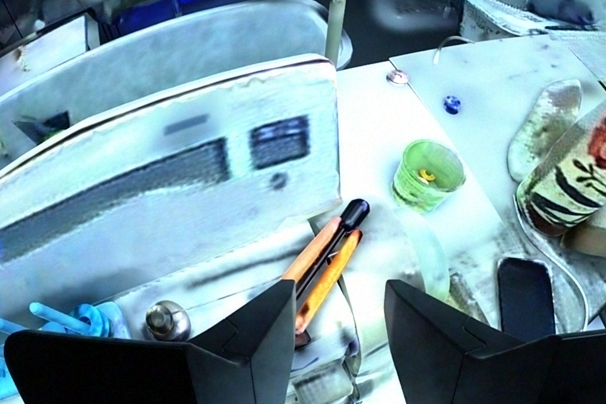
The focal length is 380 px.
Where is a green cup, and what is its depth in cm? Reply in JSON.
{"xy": [416, 155], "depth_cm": 47.0}
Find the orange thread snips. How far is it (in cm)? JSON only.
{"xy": [319, 242], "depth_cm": 20.2}
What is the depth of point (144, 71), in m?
0.65
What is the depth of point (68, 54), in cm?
90.2
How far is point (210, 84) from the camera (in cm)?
15.2
